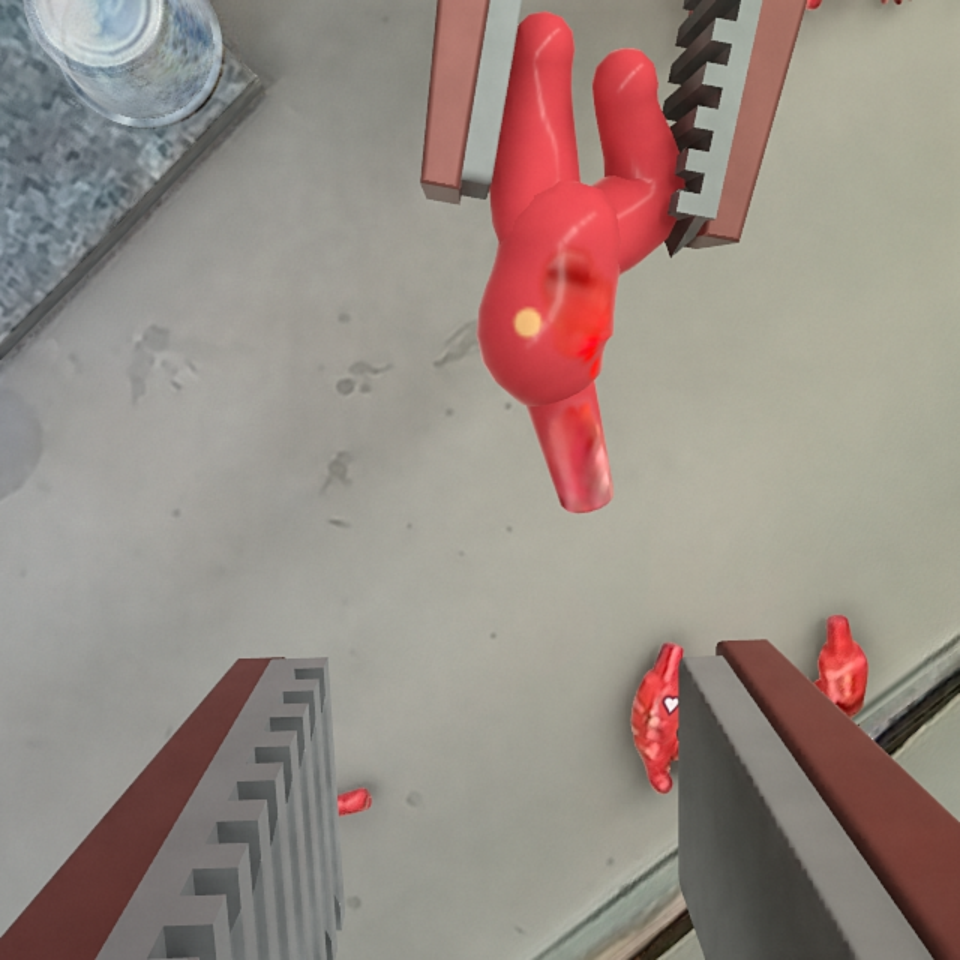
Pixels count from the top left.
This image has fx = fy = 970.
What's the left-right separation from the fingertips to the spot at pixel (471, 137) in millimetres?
3 left

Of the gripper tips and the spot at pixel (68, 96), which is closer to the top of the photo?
The spot at pixel (68, 96).

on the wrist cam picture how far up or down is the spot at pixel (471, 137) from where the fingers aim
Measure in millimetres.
50 up

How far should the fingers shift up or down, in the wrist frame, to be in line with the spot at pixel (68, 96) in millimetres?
83 up

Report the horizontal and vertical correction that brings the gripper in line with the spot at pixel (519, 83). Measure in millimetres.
2 right, 56 up

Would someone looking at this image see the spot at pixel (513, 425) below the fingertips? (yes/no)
No.

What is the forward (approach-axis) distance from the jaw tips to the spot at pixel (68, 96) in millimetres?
179

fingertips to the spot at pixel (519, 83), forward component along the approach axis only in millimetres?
36

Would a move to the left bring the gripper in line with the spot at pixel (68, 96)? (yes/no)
Yes.

